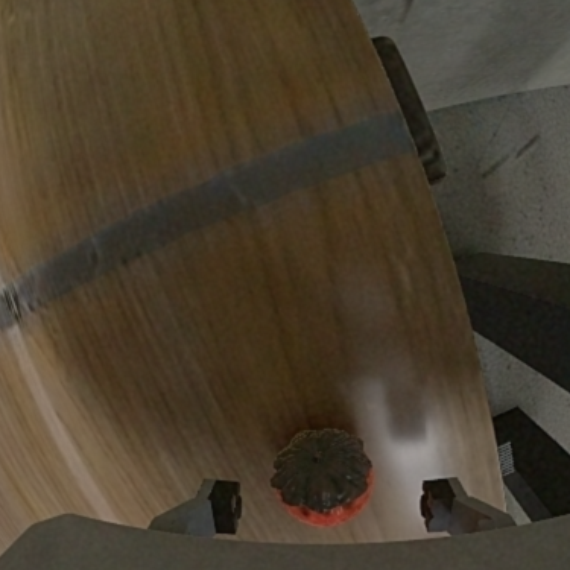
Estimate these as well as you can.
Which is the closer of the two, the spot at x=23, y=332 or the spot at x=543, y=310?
spot at x=23, y=332

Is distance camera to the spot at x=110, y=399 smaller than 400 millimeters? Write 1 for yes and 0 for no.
1

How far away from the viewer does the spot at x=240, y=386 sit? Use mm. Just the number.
173

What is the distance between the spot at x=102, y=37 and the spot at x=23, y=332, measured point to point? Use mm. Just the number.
156

